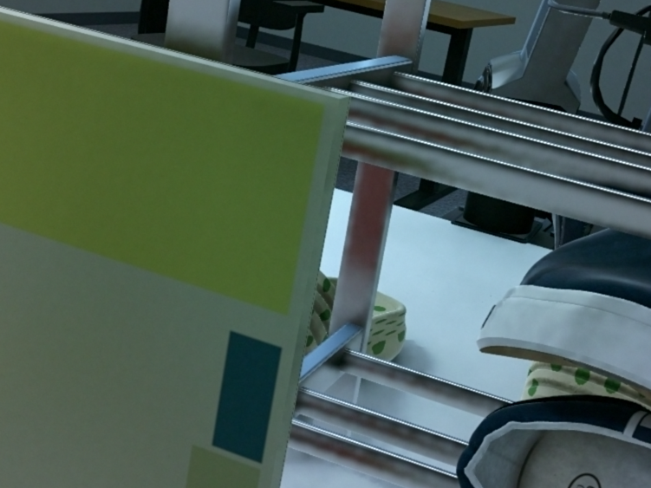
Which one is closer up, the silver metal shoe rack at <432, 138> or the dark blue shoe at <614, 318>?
the dark blue shoe

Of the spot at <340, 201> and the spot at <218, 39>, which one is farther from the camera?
The spot at <340, 201>.

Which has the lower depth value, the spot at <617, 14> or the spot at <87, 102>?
The closer one is the spot at <87, 102>.

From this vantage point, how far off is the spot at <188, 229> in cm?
33.2 cm, roughly.

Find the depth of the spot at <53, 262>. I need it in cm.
Roughly 35.4 cm from the viewpoint.

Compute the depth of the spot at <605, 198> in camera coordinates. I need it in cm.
That's 34.4 cm.

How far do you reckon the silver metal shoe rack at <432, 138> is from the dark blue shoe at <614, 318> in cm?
Around 11.2 cm, point to point.

